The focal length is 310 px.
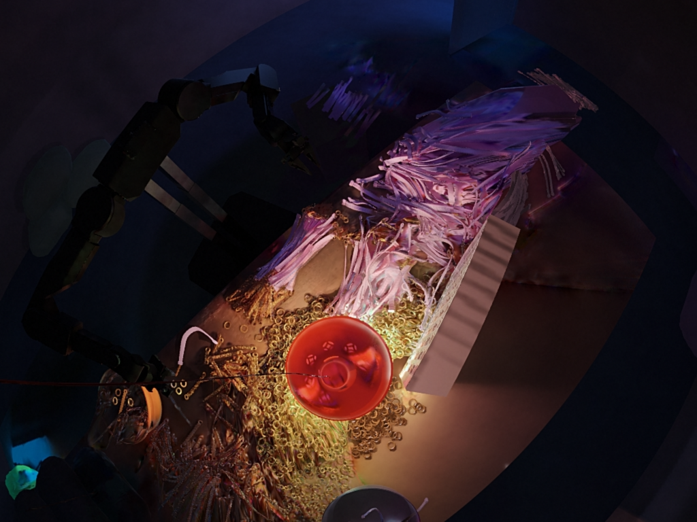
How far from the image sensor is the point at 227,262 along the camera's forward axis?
1625 mm

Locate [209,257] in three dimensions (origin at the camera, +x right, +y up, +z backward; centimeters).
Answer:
(-78.3, 1.7, -164.7)

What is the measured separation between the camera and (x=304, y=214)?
1.100 metres

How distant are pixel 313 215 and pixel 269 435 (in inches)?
29.42

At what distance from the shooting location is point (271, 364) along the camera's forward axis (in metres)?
0.982

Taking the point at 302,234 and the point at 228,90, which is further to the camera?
the point at 302,234

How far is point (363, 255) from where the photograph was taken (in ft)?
3.392

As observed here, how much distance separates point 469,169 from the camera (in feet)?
2.983

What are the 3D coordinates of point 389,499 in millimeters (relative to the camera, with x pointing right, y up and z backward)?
(133, -775, -799)

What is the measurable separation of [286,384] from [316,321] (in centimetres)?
26.7

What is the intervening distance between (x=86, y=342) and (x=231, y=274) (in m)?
1.012

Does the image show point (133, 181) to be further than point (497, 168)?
No

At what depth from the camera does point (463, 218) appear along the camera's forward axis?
3.290 ft

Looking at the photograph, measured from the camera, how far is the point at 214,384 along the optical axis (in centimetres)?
95.8

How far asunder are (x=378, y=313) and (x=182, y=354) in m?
0.744

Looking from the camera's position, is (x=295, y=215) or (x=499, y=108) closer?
(x=499, y=108)

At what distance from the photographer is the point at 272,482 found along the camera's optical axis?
0.842 meters
